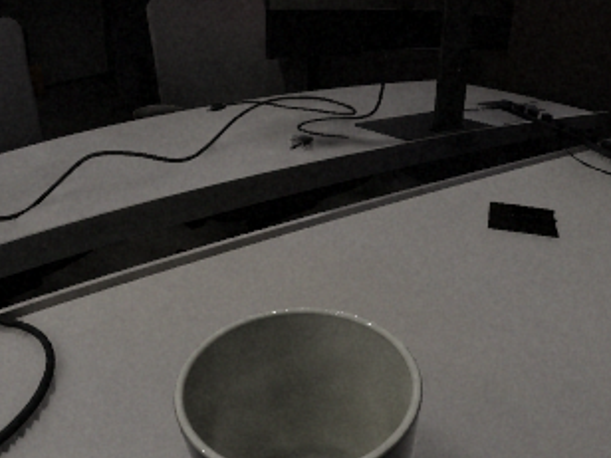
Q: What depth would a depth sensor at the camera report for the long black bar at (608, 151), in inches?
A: 26.7 in
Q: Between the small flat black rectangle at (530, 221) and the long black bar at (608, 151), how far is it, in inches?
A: 15.1 in
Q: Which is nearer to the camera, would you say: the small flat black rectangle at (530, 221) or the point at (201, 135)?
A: The small flat black rectangle at (530, 221)
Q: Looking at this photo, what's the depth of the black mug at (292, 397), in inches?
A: 7.7 in
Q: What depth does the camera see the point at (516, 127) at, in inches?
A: 33.6 in
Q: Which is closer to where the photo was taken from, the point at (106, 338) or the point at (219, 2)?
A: The point at (106, 338)
